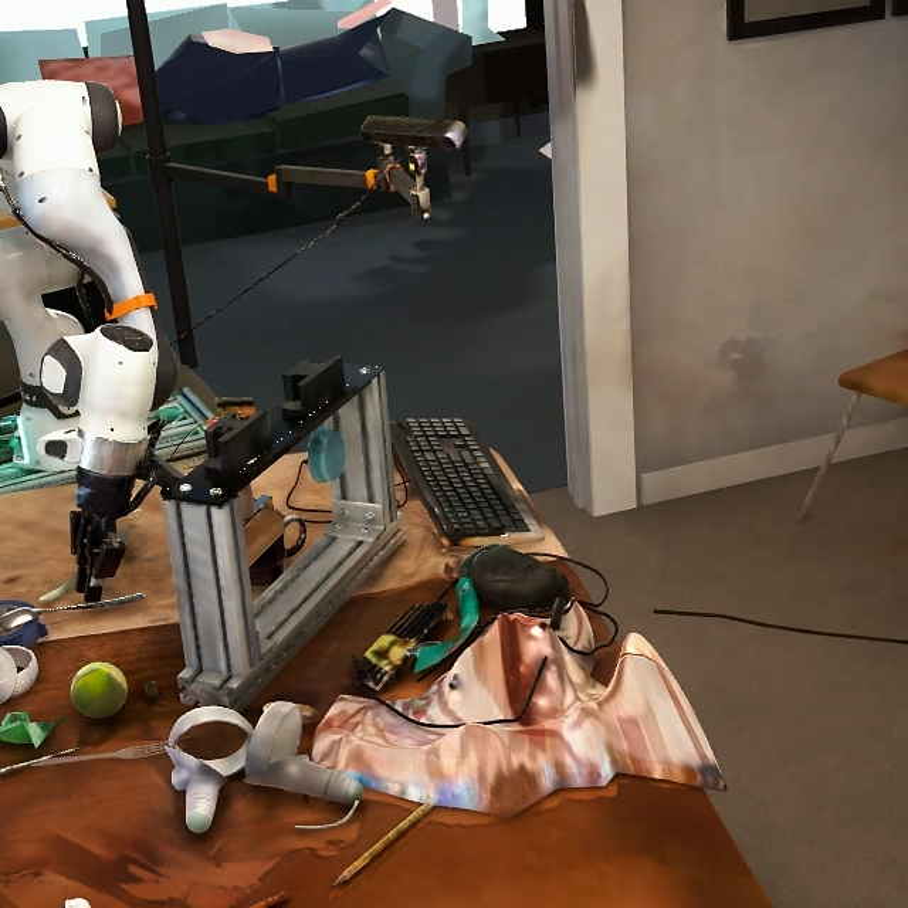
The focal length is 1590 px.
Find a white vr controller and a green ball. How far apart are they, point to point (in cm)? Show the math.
White vr controller: at (209, 778), depth ≈ 168.6 cm
Green ball: at (97, 684), depth ≈ 183.1 cm
Offset across the image ≈ 17.1 cm
Depth offset = 183.1 − 168.6 = 14.5 cm
Total distance = √(offset across the image² + depth offset²) = √(17.1² + 14.5²) = 22.4 cm
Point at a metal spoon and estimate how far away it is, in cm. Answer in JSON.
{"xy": [7, 617], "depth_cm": 203.0}
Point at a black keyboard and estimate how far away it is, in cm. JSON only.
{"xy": [457, 505], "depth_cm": 226.3}
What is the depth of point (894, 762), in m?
2.928
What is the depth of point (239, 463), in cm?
184.0
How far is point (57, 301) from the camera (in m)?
3.170
